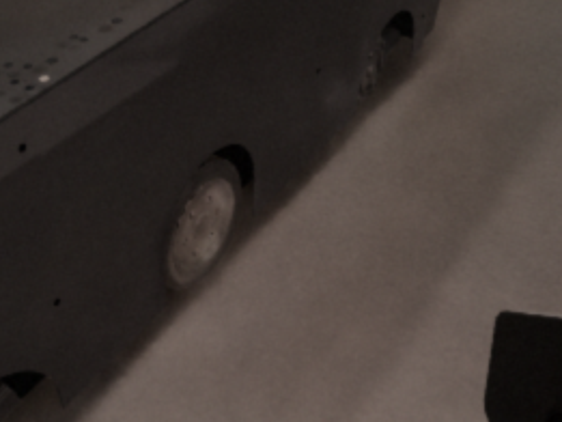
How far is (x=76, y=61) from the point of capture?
713 mm

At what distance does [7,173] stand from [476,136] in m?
0.993

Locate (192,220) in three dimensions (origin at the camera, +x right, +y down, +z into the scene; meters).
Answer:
(-0.122, 0.013, 1.034)

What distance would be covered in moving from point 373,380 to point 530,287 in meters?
0.297

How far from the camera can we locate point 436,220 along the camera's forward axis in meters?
1.275

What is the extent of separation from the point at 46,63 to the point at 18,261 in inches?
7.74

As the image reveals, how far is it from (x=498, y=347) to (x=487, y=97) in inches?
59.92

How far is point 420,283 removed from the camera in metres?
1.167

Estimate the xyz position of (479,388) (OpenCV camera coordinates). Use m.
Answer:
(0.247, 0.227, 1.027)

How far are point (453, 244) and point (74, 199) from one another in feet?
2.181

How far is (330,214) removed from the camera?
50.28 inches

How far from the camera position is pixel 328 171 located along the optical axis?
1365mm

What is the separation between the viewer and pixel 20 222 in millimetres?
710

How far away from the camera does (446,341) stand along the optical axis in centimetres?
108.4

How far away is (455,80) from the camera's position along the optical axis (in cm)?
160.6

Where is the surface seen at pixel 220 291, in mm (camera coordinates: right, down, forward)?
(-92, 120, 1133)

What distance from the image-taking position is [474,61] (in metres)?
1.667
